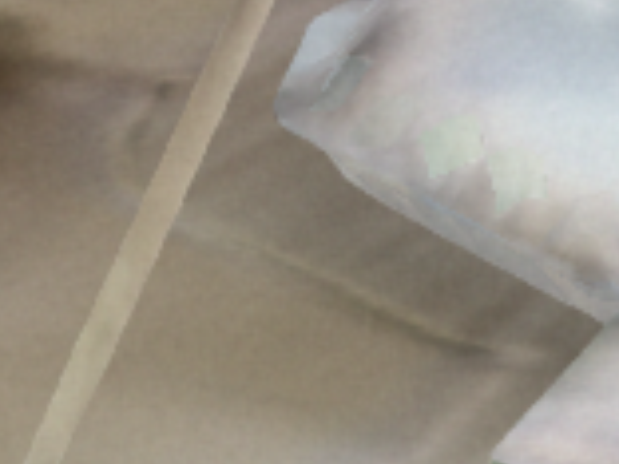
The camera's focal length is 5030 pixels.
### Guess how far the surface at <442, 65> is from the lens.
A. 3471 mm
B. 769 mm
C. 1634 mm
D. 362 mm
D

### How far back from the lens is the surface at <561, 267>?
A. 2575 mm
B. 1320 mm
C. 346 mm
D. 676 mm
C

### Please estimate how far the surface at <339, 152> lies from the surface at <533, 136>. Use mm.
16 mm

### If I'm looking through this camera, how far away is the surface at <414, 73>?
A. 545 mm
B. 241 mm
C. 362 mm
C

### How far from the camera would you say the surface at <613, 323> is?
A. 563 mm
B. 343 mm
B

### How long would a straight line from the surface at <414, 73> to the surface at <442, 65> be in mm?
2 mm

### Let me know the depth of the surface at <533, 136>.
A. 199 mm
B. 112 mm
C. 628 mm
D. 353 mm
D

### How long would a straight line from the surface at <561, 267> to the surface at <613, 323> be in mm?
6 mm

